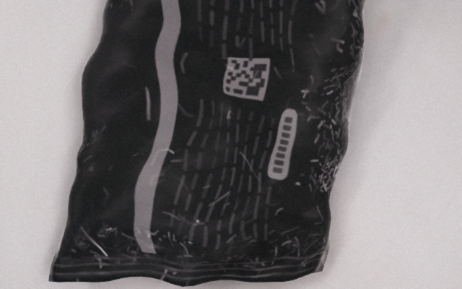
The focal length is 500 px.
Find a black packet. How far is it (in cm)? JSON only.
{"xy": [231, 178], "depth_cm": 14.3}
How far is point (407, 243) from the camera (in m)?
0.163
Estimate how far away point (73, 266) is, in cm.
15.2
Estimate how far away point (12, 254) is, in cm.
16.5
